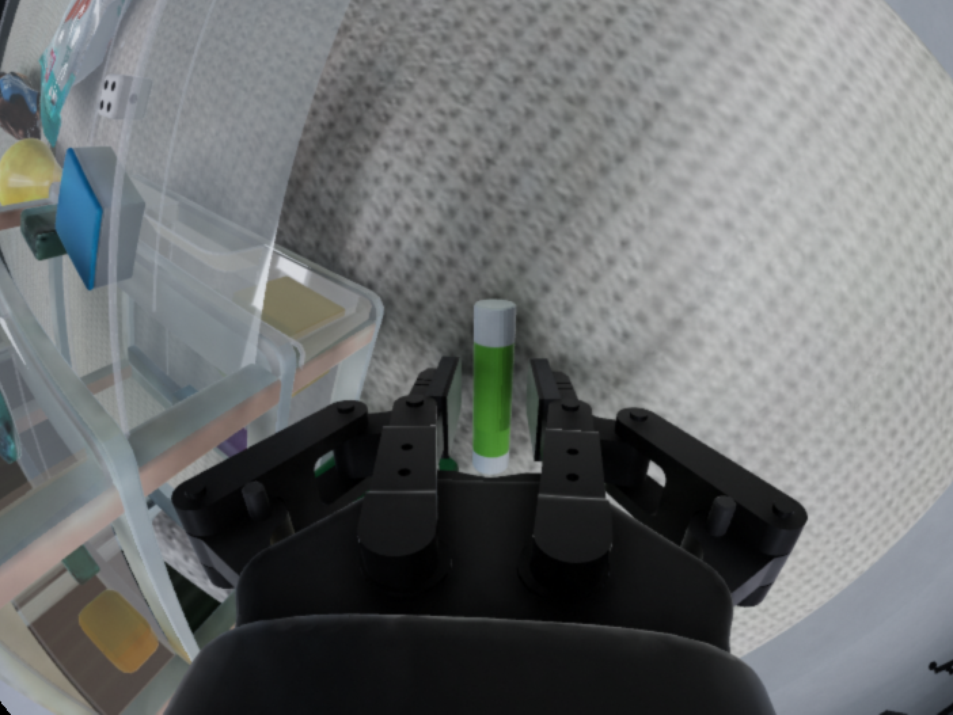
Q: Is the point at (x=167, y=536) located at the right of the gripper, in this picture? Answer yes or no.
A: No.
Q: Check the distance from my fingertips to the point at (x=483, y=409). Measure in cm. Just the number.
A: 1.3
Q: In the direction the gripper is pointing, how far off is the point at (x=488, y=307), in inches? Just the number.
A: 0.2
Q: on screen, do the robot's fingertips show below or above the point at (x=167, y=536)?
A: Above.
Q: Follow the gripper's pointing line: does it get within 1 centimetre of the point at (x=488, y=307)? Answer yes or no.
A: No.
